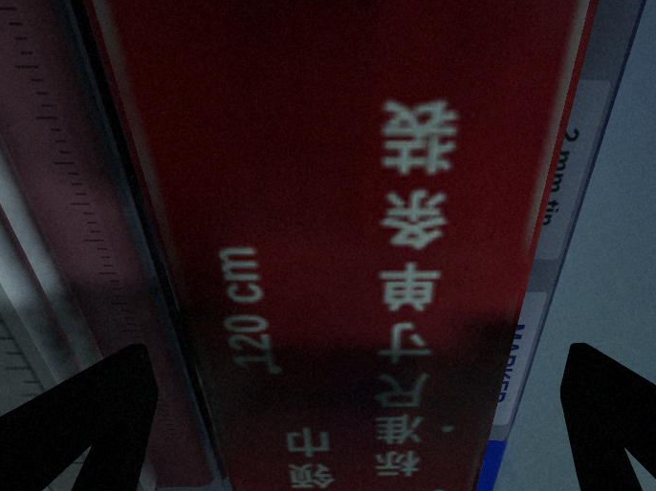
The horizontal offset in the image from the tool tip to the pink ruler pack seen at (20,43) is 0.059 m to the left.
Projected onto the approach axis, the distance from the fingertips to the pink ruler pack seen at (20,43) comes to 0.019 m.
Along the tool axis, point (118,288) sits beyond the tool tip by 0.028 m.
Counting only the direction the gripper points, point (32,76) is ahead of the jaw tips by 0.020 m.
